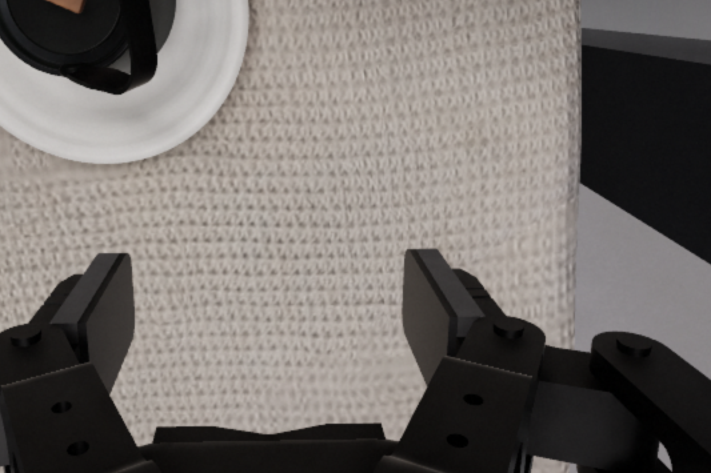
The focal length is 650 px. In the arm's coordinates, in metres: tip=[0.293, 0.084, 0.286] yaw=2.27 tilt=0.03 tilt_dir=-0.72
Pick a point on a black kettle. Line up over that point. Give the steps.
Black kettle: at (142, 15)
Going straight down, the gripper lands at: (278, 112)
Offset right in the picture ~ -0.057 m
Offset up in the picture ~ 0.061 m
Picture right, in the arm's axes = (cos(yaw), sin(yaw)) = (cos(2.27), sin(2.27)) = (-0.644, 0.765)
Picture up, in the arm's axes = (-sin(yaw), cos(yaw)) = (-0.765, -0.644)
Move = offset right * picture right + offset up * picture up = -0.057 * (-0.644, 0.765) + 0.061 * (-0.765, -0.644) = (-0.010, -0.083) m
New position = tip + move = (0.293, 0.084) + (-0.010, -0.083) = (0.283, 0.001) m
Distance to move = sqrt((-0.010)**2 + (-0.083)**2) = 0.084 m
Lined up before moving (within 0.02 m)? 0.084 >= 0.02, so no
